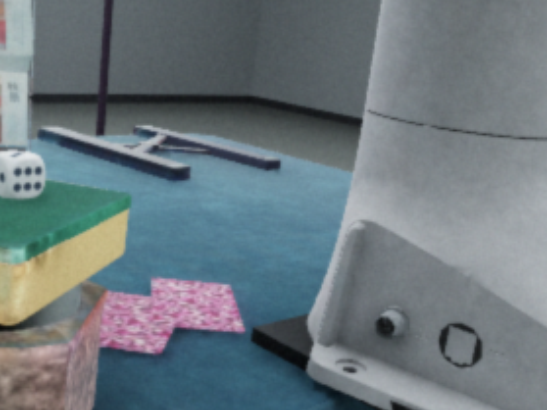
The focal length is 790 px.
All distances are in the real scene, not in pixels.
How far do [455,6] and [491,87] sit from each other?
4.3 cm

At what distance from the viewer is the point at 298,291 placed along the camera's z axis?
22.68 inches

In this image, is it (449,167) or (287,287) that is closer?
(449,167)

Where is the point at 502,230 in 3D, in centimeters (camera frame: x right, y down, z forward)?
(11.4, 1.3, 39.6)

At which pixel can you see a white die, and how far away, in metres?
(30,167), 0.325 metres

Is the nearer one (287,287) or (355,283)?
(355,283)

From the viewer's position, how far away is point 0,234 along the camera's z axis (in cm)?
27.5

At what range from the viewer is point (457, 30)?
396 mm

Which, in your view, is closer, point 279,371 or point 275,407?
point 275,407

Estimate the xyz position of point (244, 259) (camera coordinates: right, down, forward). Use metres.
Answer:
(-0.024, 0.044, 0.634)

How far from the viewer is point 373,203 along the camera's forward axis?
0.429m

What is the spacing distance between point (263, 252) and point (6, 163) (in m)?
0.361

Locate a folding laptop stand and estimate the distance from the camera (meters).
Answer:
[165, 167], 0.885 meters

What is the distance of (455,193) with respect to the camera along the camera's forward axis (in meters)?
0.405

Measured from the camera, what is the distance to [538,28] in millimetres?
393

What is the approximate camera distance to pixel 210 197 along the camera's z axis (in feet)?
2.734

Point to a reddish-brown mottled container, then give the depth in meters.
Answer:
(42, 395), 0.298 meters

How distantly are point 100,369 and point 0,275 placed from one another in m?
0.162

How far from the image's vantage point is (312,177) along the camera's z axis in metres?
1.008

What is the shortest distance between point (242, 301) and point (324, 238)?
0.663ft
